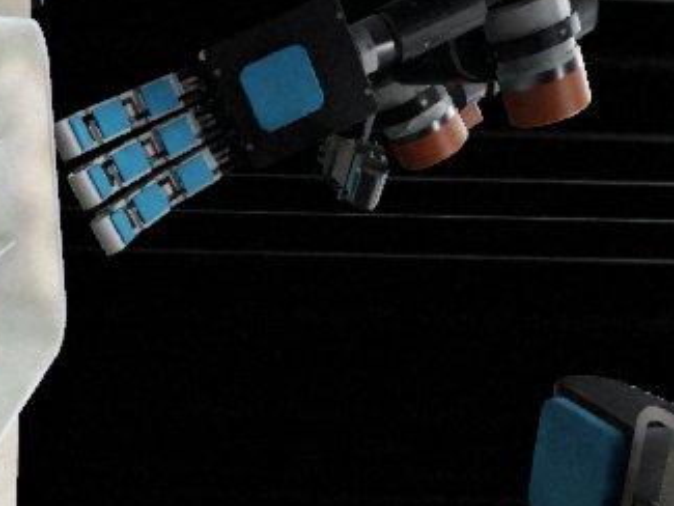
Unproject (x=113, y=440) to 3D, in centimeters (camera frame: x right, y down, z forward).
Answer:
(-49.3, 41.0, 150.7)

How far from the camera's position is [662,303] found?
1790 millimetres

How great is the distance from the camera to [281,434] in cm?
153.0

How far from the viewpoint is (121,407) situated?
152.5cm

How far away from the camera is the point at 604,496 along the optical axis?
113mm

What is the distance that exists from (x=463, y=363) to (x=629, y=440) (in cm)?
156.4

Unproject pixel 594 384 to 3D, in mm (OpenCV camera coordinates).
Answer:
(45, 24, 131)

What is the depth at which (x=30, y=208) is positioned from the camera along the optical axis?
42.4 cm

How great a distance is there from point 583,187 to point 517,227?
194mm

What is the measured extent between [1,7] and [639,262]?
1.580m

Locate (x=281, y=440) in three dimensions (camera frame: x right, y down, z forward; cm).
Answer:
(-12.8, 41.0, 154.0)

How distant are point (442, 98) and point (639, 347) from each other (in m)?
1.071

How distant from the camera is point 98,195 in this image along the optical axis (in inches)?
18.55

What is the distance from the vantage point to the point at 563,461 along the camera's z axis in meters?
0.122

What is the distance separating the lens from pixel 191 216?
1.690m

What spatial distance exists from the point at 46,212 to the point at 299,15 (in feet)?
0.832

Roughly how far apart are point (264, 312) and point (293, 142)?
1.113 m

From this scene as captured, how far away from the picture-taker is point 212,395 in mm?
1588
